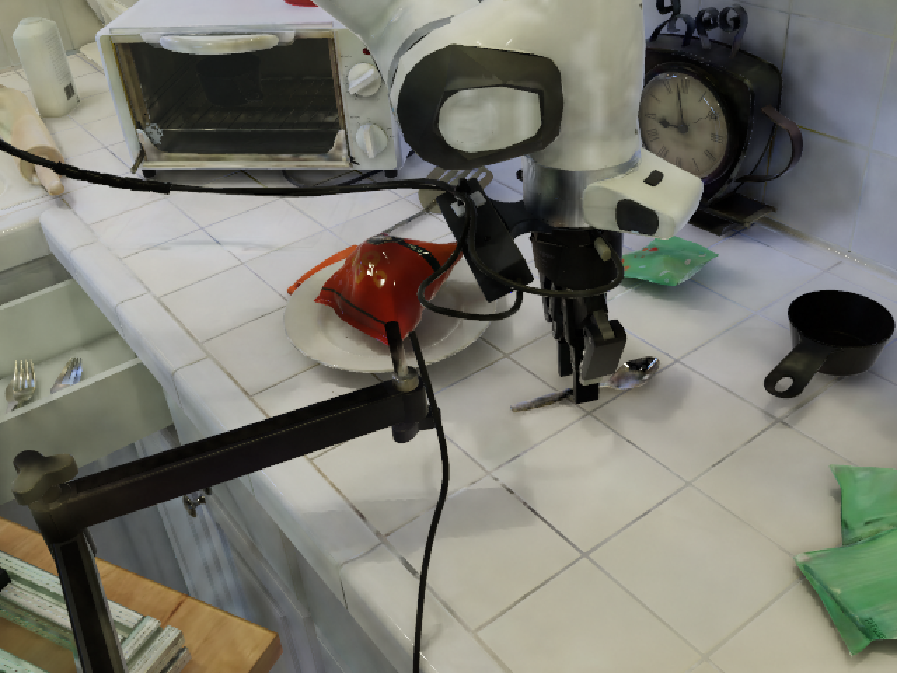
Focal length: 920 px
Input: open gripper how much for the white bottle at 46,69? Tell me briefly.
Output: The white bottle at 46,69 is approximately 6.9 cm in width.
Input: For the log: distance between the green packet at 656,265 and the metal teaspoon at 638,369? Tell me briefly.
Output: The distance from the green packet at 656,265 to the metal teaspoon at 638,369 is 14.8 cm.
